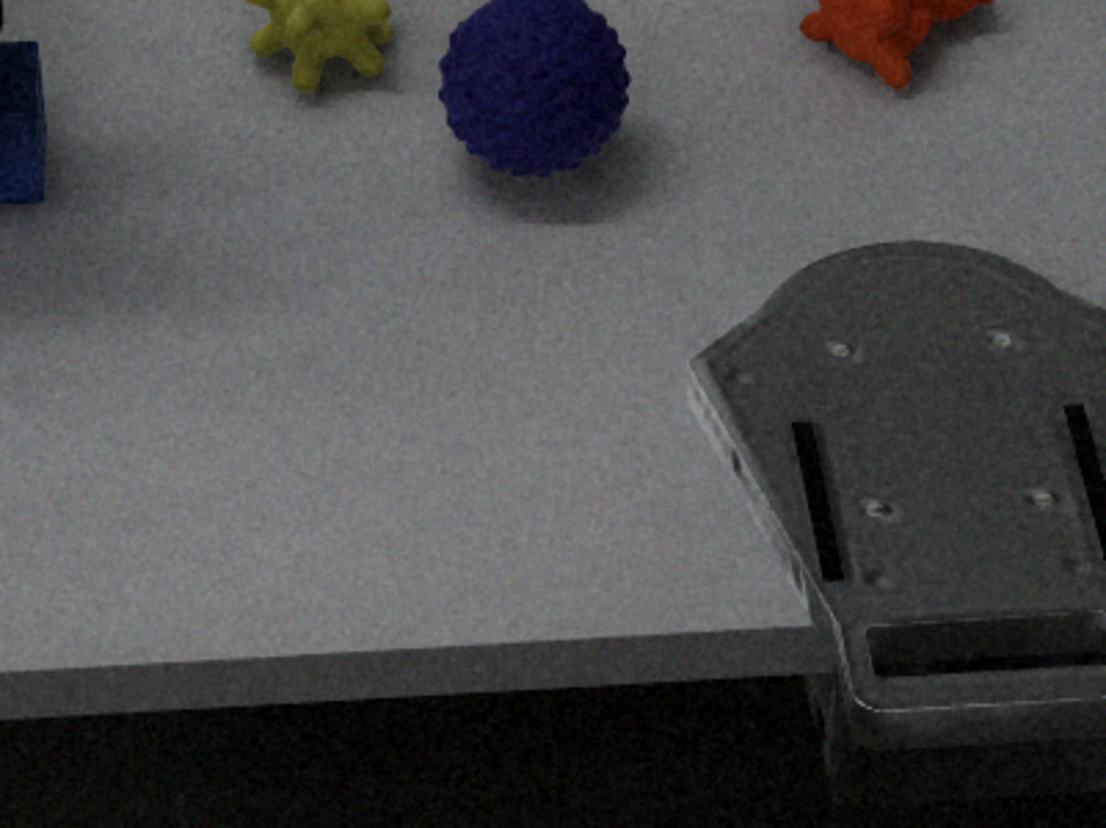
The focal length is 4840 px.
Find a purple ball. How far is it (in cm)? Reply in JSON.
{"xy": [500, 62], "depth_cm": 213.6}
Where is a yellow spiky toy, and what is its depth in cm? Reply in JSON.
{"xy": [337, 9], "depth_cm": 222.7}
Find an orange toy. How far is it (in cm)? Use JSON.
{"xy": [892, 26], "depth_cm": 220.0}
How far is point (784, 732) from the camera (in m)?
2.917
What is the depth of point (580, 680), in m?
1.968
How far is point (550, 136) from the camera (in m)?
2.139
